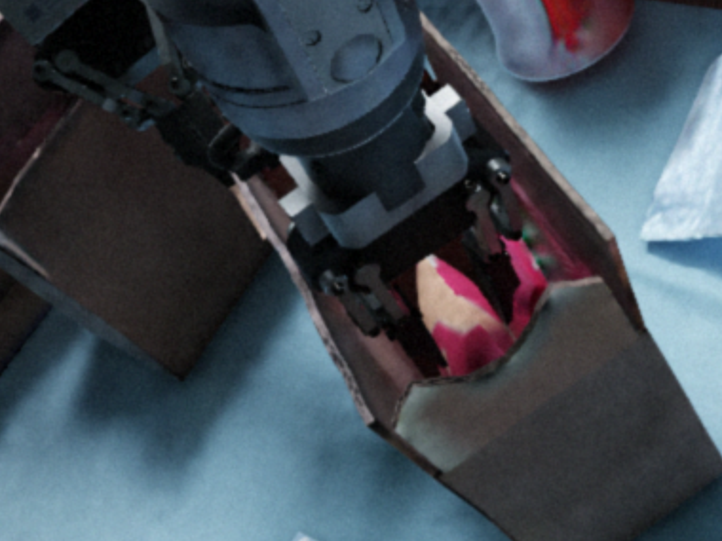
Give the 3D distance separating the spot at (265,268) and the spot at (225,293). Answer in mm. -> 35
the camera and the spot at (420,65) less than 700 mm apart? True or false? -> True
what depth is the spot at (50,272) at
Answer in mm. -> 705
How far is the spot at (265,268) from me, looking through this camera in mm? -> 817
How much distance separates the camera from the spot at (4,471) in mm? -> 842
Camera distance of the spot at (4,44) in mm? -> 775
